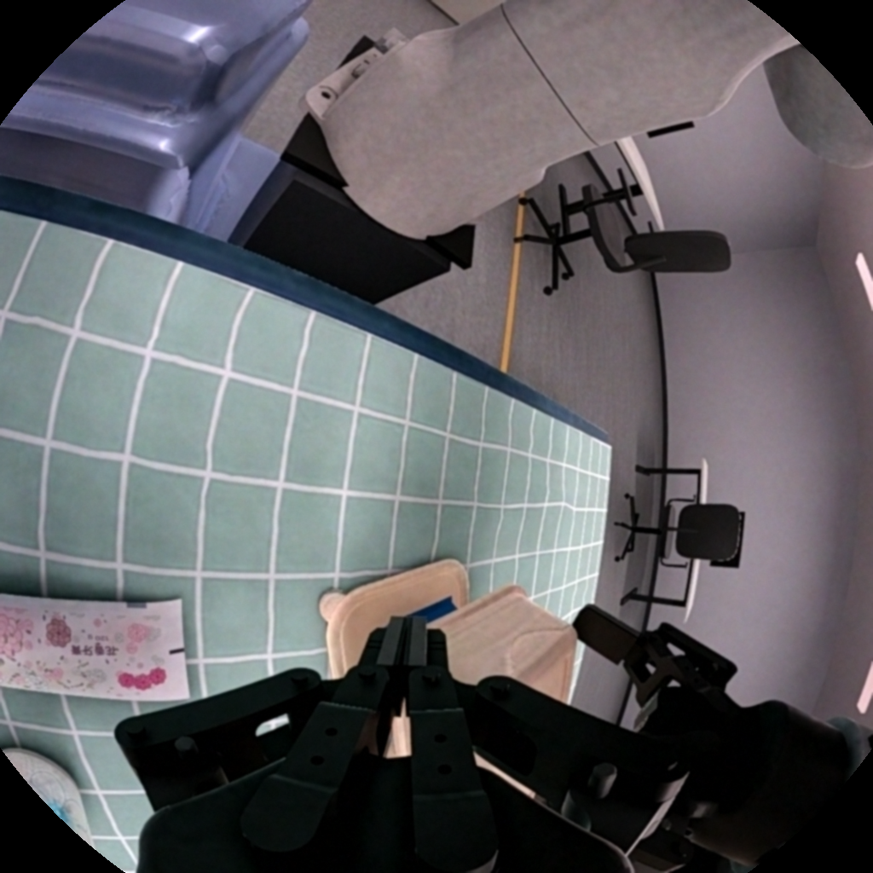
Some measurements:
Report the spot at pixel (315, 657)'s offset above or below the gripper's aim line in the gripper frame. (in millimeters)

Down 49mm.

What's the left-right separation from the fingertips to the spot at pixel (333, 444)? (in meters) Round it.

Left 0.05m.

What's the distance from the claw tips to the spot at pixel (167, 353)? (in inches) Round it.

Around 6in.

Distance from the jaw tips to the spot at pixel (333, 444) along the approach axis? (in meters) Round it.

Around 0.07m.

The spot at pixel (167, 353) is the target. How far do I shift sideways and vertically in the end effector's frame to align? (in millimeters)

Left 111mm, then up 116mm.

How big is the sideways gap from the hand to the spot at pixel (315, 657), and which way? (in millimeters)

Left 60mm.

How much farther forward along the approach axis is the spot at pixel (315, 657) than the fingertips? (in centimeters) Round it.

Around 6cm.

